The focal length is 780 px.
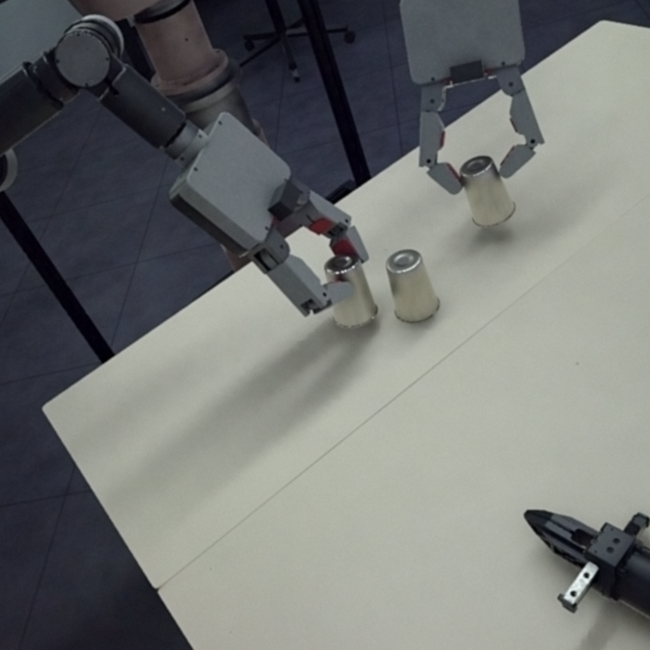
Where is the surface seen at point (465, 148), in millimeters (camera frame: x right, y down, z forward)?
(230, -290, 1276)

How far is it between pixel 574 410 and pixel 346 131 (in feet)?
5.260

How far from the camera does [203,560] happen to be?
0.842m

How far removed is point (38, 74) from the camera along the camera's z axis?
0.853 metres

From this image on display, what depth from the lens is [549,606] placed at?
0.698 m

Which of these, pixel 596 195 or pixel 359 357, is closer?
pixel 359 357

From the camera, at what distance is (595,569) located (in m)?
0.657

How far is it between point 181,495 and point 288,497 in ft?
0.453

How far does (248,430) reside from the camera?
96.2cm

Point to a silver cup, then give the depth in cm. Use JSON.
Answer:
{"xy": [408, 286], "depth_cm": 97.6}

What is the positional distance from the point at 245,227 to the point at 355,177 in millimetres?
1595

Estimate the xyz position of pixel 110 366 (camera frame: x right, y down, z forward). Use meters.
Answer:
(-0.315, 0.061, 1.136)

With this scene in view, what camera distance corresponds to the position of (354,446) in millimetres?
894

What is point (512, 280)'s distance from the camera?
1.016 m

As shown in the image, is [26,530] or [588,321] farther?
[26,530]

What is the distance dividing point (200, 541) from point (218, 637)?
11.9 centimetres

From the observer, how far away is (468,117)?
1.344 meters

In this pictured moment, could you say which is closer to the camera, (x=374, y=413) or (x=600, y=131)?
(x=374, y=413)
